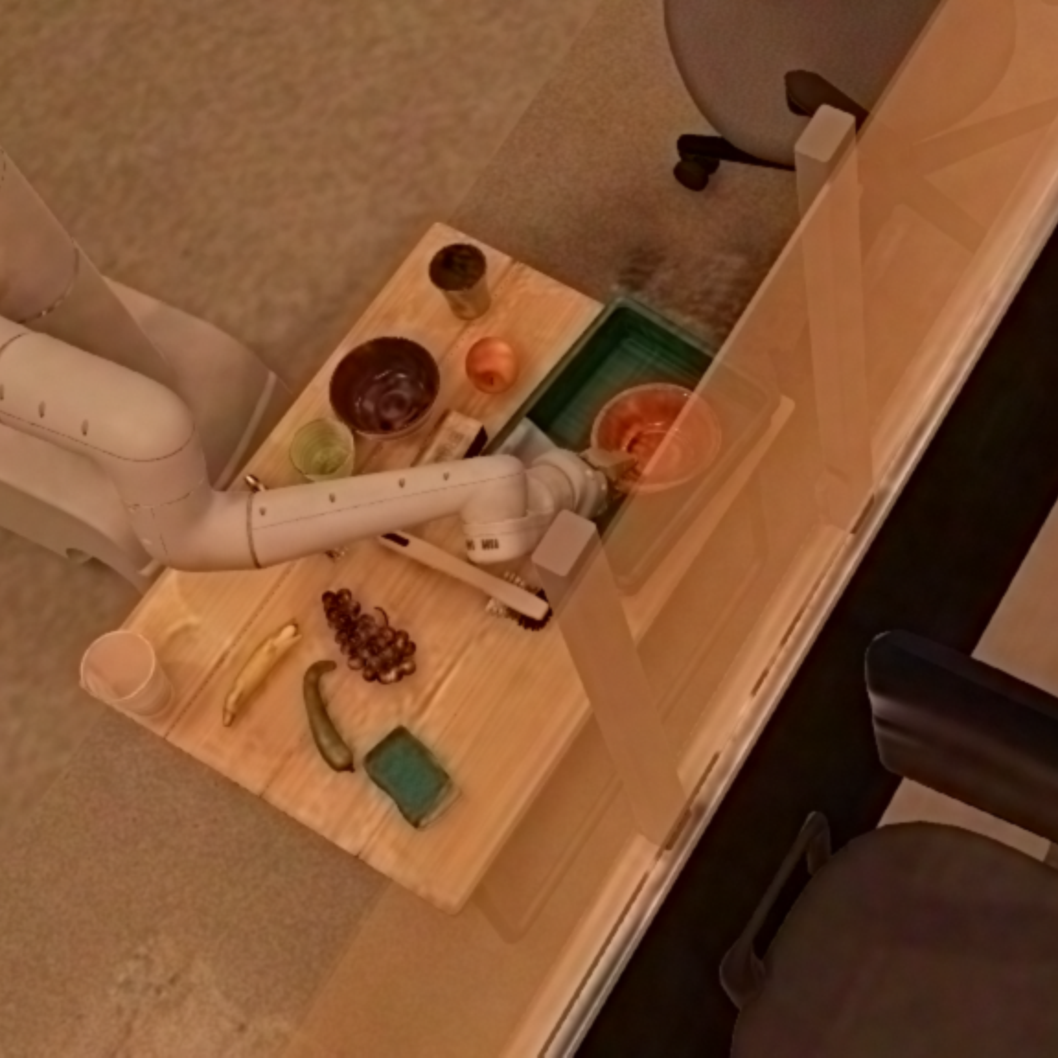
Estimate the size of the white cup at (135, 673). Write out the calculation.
Actual size ≈ 11.9 cm
Edge pixels: (85, 653), (172, 688)
Size in the image = √((172 - 85)² + (688 - 653)²) = 94 px
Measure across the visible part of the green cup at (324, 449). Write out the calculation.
Actual size ≈ 8.6 cm
Edge pixels: (288, 449), (354, 449)
Size in the image = 354 - 288 = 66 px
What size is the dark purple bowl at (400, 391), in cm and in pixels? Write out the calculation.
Actual size ≈ 14.4 cm
Edge pixels: (329, 389), (439, 389)
Size in the image = 439 - 329 = 110 px
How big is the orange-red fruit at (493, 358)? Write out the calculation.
Actual size ≈ 7.4 cm
Edge pixels: (493, 336), (493, 393)
Size in the image = 393 - 336 = 57 px
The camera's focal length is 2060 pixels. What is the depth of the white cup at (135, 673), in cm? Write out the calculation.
Depth = focal length × actual size / size in the image = 2060 × 11.9 / 94 = 260.8 cm
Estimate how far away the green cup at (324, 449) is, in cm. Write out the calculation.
Depth = focal length × actual size / size in the image = 2060 × 8.6 / 66 = 268.4 cm
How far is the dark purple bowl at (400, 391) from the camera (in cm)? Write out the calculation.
Depth = focal length × actual size / size in the image = 2060 × 14.4 / 110 = 269.7 cm
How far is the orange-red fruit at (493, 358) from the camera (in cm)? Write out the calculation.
Depth = focal length × actual size / size in the image = 2060 × 7.4 / 57 = 267.4 cm
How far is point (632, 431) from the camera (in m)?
2.66
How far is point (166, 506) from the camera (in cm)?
228.0
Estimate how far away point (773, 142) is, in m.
2.75
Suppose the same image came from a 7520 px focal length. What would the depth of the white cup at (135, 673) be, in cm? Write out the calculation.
Depth = focal length × actual size / size in the image = 7520 × 11.9 / 94 = 952.0 cm
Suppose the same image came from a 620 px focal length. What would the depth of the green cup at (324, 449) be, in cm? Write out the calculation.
Depth = focal length × actual size / size in the image = 620 × 8.6 / 66 = 80.8 cm
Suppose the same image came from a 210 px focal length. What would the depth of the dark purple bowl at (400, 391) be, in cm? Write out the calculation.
Depth = focal length × actual size / size in the image = 210 × 14.4 / 110 = 27.5 cm
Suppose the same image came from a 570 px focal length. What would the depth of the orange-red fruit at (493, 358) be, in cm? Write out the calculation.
Depth = focal length × actual size / size in the image = 570 × 7.4 / 57 = 74.0 cm
